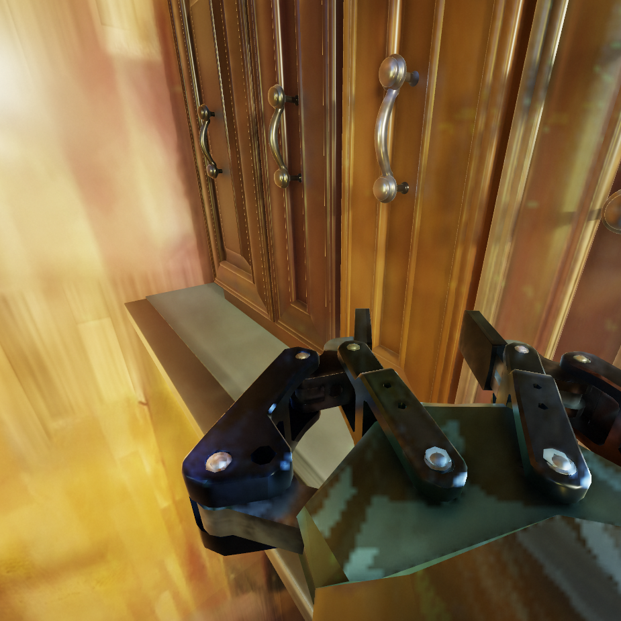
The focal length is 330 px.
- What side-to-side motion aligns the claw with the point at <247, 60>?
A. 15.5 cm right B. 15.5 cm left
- B.
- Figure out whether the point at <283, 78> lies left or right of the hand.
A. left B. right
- A.
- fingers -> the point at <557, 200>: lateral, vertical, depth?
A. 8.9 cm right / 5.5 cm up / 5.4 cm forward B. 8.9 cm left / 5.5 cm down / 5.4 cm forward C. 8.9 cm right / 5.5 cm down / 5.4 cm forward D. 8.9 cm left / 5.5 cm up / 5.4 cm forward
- A.
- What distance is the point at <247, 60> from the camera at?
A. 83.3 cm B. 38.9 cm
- B.
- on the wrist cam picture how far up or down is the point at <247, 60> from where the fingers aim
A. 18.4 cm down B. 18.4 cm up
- B.
